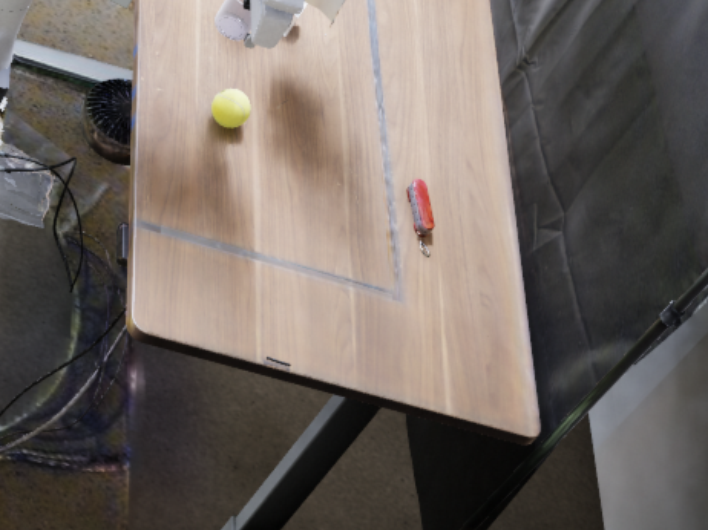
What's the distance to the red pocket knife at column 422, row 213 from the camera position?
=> 4.10 m.
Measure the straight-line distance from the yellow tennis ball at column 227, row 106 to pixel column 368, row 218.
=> 0.31 m.
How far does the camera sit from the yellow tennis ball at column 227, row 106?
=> 3.99 m.
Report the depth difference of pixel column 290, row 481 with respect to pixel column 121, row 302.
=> -0.87 m.
